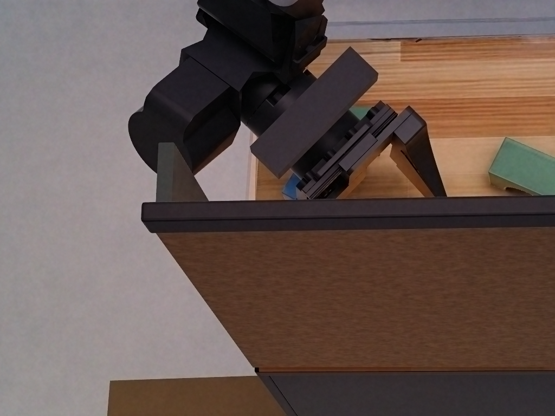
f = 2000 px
Does the gap between the lens and point (492,224) exceed 0.7 m?
1. No
2. Yes
2
Work out how far point (307,312) is from the camera's viewpoint.
1. 3.6 m
2. 1.3 m
3. 6.2 m
4. 2.2 m
2
For this image, determine the depth of point (408,301).
1. 1.2 m
2. 2.4 m
3. 1.7 m
1
Camera distance of point (223,83)?
1. 2.4 m
2. 1.3 m
2
